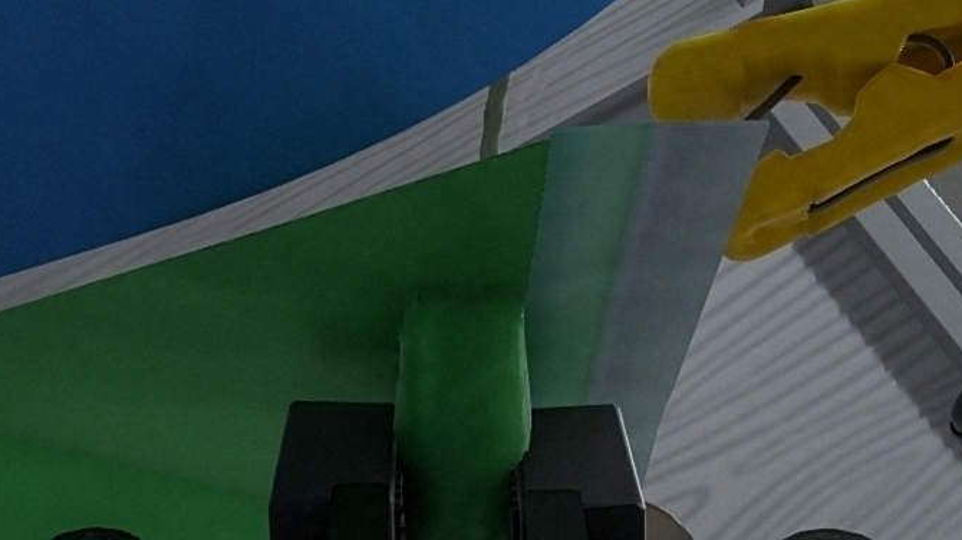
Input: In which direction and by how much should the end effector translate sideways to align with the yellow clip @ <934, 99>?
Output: 5.4 cm right.
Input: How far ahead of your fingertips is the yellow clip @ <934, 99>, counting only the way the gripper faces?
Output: 6.8 cm.
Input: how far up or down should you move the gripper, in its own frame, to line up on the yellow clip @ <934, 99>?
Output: 0.9 cm up.
